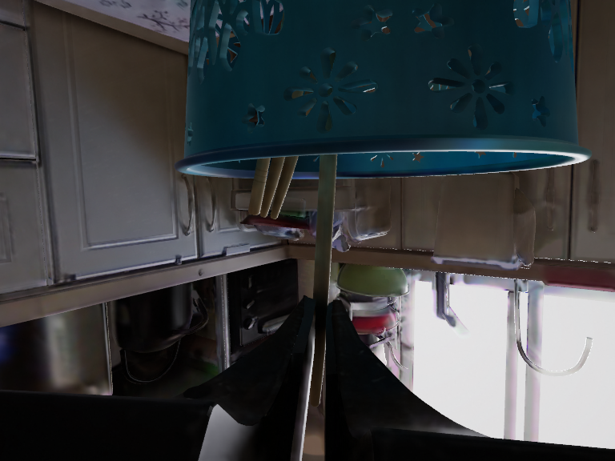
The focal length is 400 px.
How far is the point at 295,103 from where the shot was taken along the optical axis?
85mm

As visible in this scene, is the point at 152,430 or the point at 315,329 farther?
the point at 315,329

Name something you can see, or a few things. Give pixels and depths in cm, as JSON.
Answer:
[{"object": "chopstick", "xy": [259, 182], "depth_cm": 17.9}]

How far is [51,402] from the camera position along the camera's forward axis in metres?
0.029

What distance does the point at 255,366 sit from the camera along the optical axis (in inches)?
3.28

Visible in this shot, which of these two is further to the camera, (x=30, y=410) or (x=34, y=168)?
(x=34, y=168)

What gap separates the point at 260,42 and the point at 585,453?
0.292 feet

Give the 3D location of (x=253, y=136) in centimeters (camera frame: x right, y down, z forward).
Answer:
(-1.2, -2.1, 9.0)

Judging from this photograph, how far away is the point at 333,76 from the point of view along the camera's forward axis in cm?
8.2

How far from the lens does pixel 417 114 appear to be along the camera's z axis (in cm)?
8.0

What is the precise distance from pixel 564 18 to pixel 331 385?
104 mm

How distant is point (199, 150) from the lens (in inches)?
4.11

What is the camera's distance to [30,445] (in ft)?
0.090

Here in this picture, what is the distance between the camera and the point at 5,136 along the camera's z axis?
0.639m

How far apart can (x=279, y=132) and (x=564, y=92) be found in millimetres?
69

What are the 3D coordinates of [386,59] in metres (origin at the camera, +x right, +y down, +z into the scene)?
(0.016, -0.034, 0.080)

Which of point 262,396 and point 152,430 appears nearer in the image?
point 152,430
